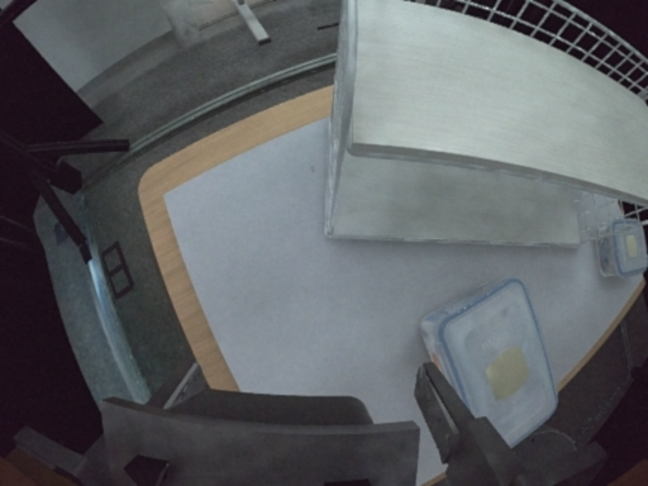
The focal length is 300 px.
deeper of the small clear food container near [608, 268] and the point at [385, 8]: the small clear food container near [608, 268]
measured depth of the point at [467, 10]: 37.6 inches
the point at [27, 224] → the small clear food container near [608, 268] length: 69.6 inches
